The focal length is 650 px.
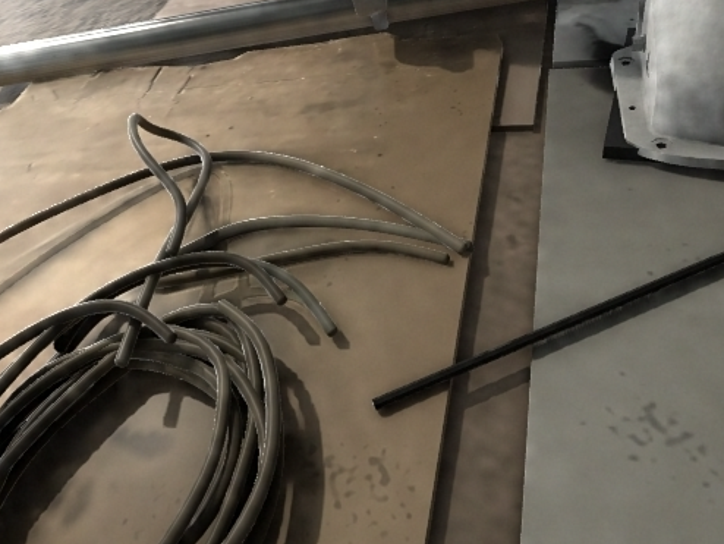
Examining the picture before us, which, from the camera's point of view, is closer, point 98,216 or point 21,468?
point 21,468

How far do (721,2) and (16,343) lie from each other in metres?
0.605

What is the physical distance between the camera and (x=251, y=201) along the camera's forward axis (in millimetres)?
621

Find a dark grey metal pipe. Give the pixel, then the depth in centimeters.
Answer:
(63, 49), 85.5 centimeters

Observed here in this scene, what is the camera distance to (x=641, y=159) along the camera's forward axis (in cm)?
56.6

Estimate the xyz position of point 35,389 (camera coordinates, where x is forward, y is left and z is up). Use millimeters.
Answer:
(471, 237, -85)

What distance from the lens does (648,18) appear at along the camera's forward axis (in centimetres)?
58.8

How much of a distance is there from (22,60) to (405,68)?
1.762 feet

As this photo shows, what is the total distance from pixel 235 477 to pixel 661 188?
15.85 inches

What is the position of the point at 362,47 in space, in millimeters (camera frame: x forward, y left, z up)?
(773, 0, 270)

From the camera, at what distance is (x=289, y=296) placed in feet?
1.745

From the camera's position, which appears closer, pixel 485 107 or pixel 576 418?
pixel 576 418

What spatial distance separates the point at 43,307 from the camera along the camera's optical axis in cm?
57.8

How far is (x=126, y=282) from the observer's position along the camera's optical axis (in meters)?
0.509

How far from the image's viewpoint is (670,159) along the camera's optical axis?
0.546 m

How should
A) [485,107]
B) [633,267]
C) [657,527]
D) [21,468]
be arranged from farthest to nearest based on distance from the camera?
[485,107]
[633,267]
[21,468]
[657,527]

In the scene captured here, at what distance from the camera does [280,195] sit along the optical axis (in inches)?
24.35

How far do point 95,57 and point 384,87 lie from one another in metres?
0.420
